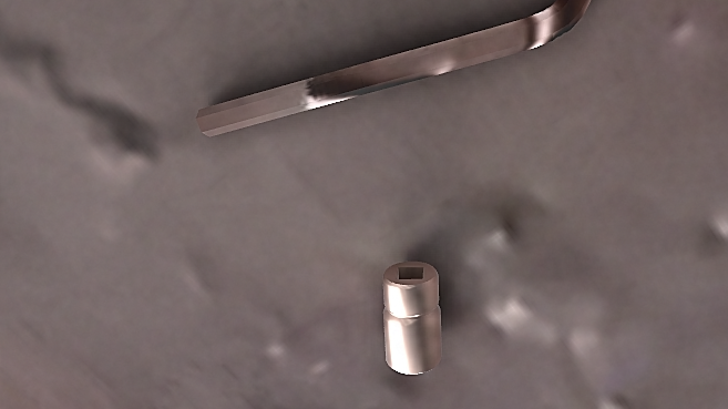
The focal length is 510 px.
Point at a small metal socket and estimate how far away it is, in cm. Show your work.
Location: (404, 305)
Edge pixels: (410, 261), (414, 374)
Size in the image = sqrt((414 - 410)^2 + (374 - 261)^2) = 113 px
True size ≈ 2.8 cm
Depth = focal length * true size / size in the image = 510 * 2.8 / 113 = 12.6 cm
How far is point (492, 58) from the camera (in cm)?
11.7
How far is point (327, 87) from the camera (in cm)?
11.7
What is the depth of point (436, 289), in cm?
12.7
